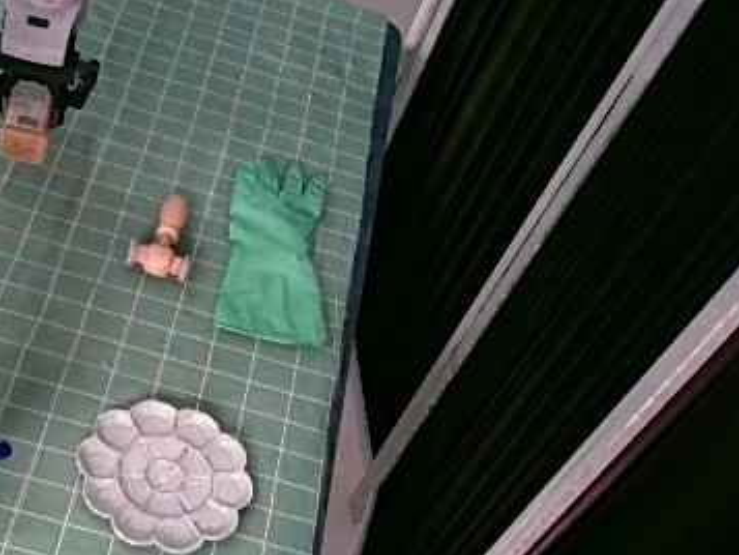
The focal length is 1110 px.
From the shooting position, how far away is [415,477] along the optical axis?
5.373ft

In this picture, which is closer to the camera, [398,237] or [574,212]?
[574,212]

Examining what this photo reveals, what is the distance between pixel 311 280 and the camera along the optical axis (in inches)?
52.42

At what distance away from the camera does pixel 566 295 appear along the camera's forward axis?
1.247 m

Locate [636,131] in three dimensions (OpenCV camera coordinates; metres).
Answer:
(0.288, -0.155, 1.262)

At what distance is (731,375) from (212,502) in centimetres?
53.4

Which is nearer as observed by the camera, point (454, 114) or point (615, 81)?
point (615, 81)

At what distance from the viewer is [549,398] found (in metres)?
1.125

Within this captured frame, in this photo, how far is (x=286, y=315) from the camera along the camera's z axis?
128.4cm

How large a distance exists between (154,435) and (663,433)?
0.525 m

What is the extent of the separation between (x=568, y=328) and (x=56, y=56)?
0.587m

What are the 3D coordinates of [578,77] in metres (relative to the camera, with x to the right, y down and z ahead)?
(0.258, -0.245, 1.448)

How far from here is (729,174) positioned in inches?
35.84

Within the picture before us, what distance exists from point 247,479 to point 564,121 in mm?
654

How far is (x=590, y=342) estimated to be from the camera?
107.1 centimetres

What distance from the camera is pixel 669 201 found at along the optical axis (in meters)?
1.035
